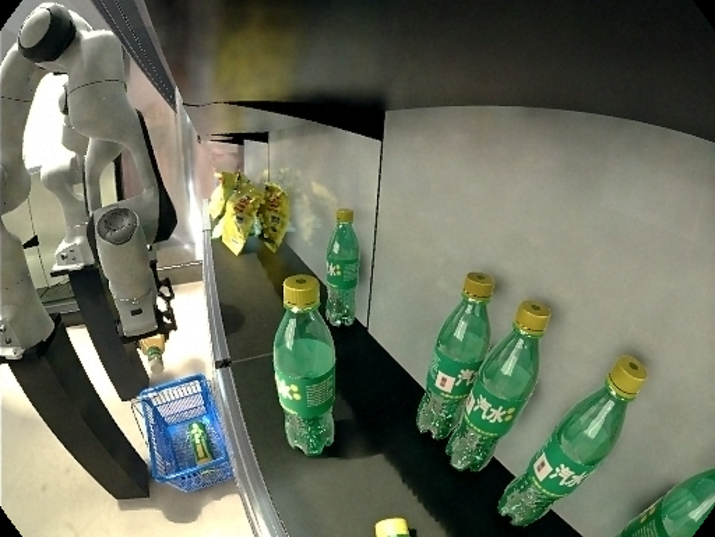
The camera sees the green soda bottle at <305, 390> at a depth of 10 inches.
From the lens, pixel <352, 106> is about 16 inches away.
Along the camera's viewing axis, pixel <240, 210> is 35 inches out.
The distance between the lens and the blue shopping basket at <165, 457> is 27 inches.
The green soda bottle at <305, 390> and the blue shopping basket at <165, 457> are 35 inches apart.
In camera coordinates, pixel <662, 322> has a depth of 5 inches.
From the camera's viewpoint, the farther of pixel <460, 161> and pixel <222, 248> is pixel <222, 248>.
